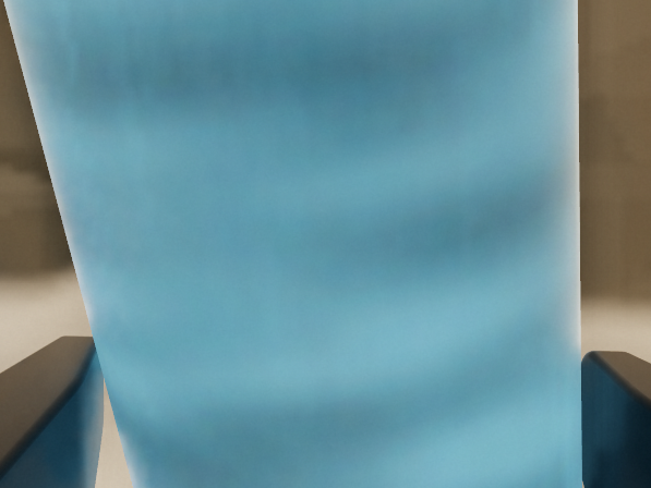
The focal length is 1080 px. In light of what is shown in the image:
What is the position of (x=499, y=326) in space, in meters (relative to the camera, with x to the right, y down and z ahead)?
(0.014, 0.007, 0.087)

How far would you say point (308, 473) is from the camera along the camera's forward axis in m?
0.087

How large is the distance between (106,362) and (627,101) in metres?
0.075

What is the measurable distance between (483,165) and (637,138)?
0.062m

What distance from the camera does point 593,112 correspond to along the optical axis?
136 mm

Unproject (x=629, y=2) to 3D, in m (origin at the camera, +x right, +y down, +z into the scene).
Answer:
(0.037, -0.030, 0.134)

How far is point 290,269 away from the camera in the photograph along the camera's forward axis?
80 millimetres

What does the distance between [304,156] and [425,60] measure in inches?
0.43

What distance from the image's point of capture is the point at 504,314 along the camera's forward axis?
0.087m

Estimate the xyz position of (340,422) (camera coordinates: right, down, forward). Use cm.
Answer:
(0.1, 1.4, 8.5)

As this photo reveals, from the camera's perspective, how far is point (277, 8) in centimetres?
7.3

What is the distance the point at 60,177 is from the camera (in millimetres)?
89

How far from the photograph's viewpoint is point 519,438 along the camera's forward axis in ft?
0.303

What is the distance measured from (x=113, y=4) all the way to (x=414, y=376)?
1.43 inches

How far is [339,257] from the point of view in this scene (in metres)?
0.080

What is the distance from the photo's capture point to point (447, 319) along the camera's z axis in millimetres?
84

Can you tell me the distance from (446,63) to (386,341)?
0.022 meters

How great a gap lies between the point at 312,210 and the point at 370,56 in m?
0.012
